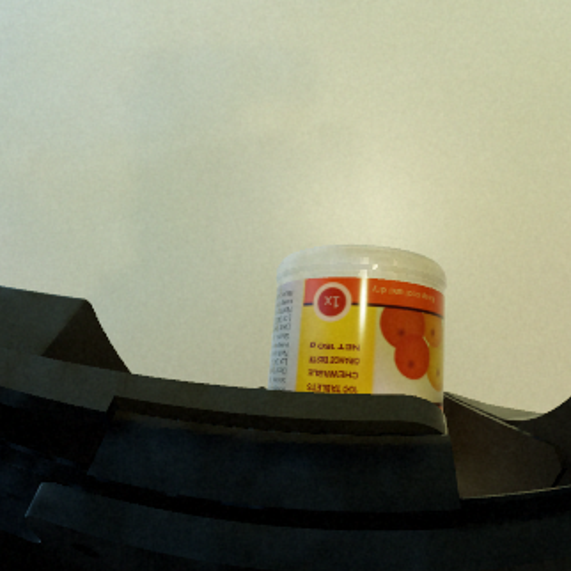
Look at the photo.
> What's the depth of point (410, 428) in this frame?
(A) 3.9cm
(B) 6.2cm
A
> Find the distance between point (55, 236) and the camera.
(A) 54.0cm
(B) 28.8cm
B
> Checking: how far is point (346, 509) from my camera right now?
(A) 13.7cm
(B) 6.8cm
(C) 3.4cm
C
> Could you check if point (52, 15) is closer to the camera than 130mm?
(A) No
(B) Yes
A
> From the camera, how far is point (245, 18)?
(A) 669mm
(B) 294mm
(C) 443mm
B
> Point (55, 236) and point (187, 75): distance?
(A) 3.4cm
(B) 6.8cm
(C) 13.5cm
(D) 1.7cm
C
